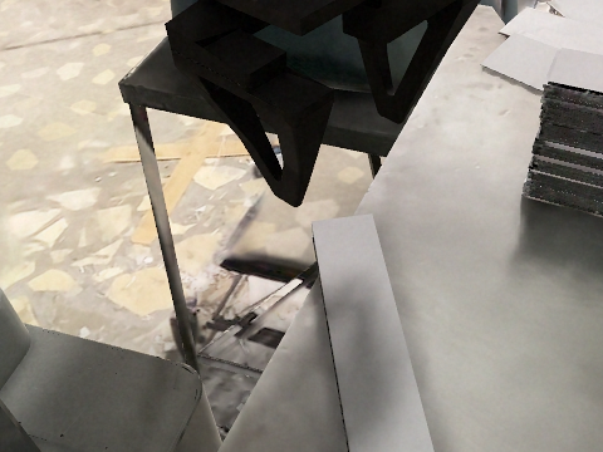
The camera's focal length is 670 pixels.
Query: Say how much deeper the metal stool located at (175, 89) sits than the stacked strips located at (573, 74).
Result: 17.3 in
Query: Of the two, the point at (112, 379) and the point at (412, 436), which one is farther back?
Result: The point at (112, 379)
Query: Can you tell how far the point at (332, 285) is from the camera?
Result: 14.0 in
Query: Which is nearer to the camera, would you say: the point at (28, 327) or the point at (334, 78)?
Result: The point at (334, 78)
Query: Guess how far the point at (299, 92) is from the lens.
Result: 9.0 in
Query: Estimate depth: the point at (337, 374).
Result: 12.5 in
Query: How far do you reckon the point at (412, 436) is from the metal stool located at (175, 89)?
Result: 23.4 in
